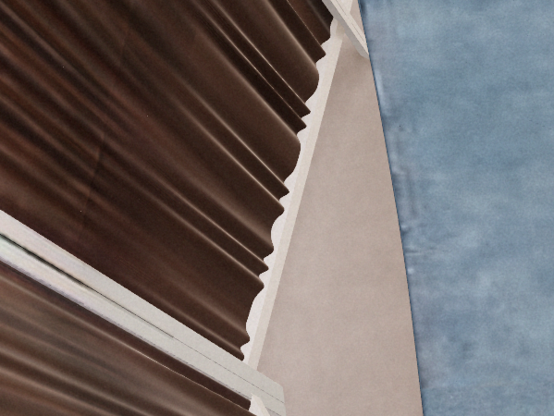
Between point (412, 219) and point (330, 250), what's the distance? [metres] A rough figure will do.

0.8

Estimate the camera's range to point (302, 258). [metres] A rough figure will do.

1.7

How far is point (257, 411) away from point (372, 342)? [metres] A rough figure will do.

0.2

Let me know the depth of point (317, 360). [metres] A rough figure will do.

1.7

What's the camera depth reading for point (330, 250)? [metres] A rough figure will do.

1.7

